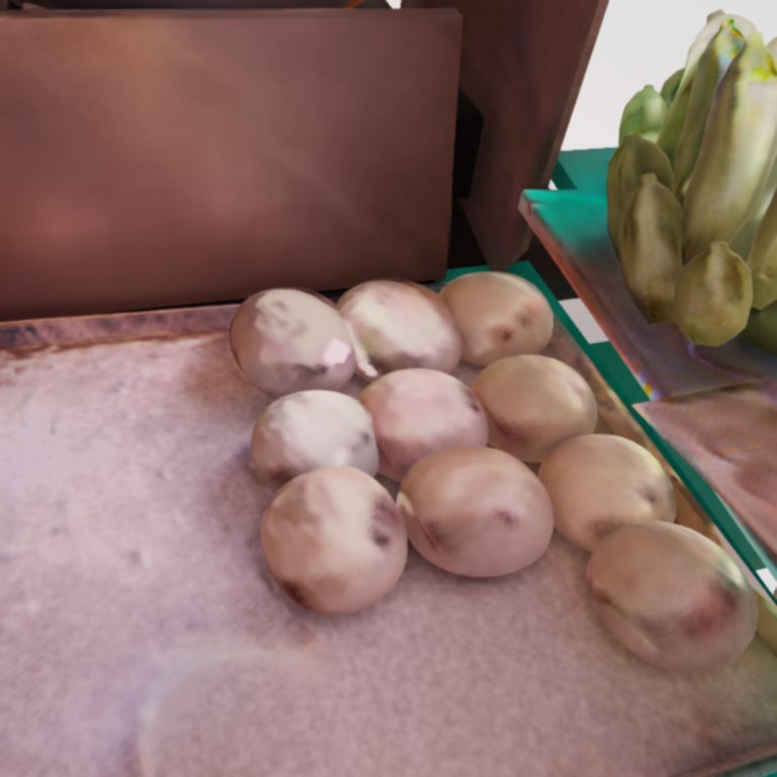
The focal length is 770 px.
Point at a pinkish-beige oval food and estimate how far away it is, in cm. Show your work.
Position in the image: (447, 507)
Opposite edges: (475, 446), (475, 576)
Size in the image = 576 - 446 = 130 px
Actual size ≈ 6.8 cm
Depth = focal length · actual size / size in the image = 770 · 6.8 / 130 = 40.3 cm
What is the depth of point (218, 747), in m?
0.32
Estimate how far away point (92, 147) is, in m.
0.47
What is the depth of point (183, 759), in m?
0.32
